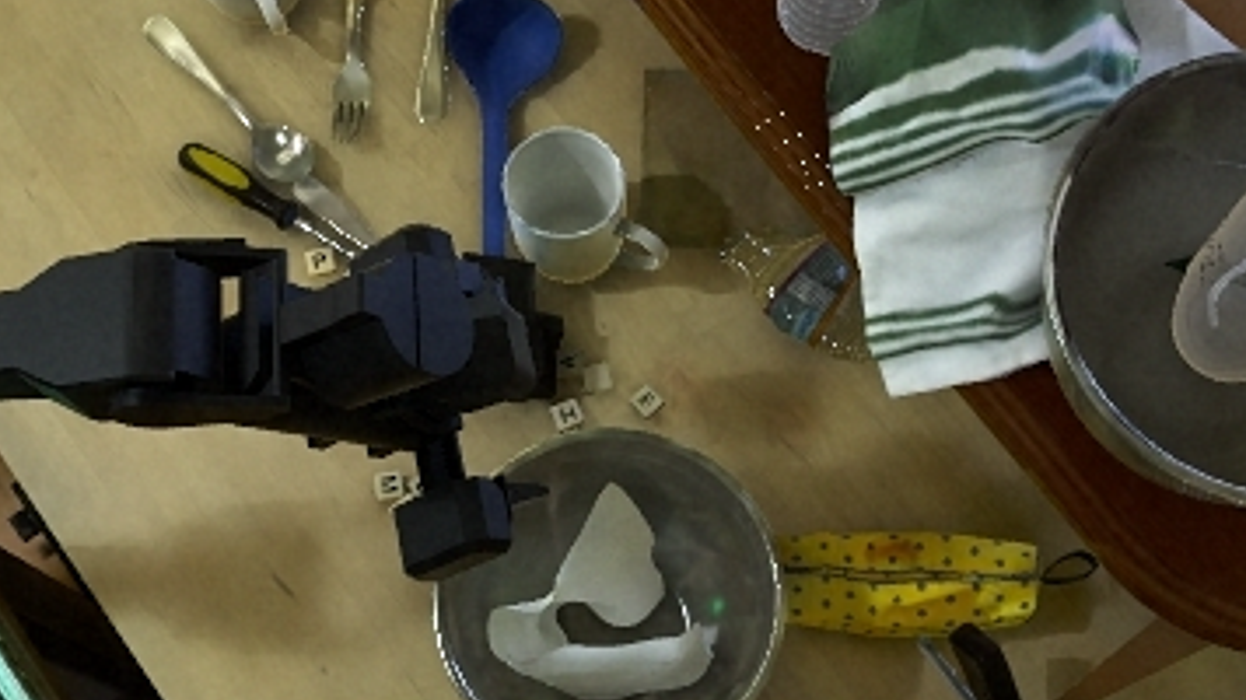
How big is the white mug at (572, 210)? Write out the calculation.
Physical size ≈ 10.4 cm
Edges: (532, 135), (604, 268)
Apparent size = √((604 - 532)² + (268 - 135)²) = 151 px
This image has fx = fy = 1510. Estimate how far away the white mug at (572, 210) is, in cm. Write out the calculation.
Depth = focal length · physical size / apparent size = 1510 · 10.4 / 151 = 104.0 cm
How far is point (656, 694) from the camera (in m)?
1.024
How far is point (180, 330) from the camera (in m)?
0.647
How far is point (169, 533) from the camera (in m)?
1.043
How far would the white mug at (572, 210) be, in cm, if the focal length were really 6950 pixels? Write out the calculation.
Depth = focal length · physical size / apparent size = 6950 · 10.4 / 151 = 478.7 cm
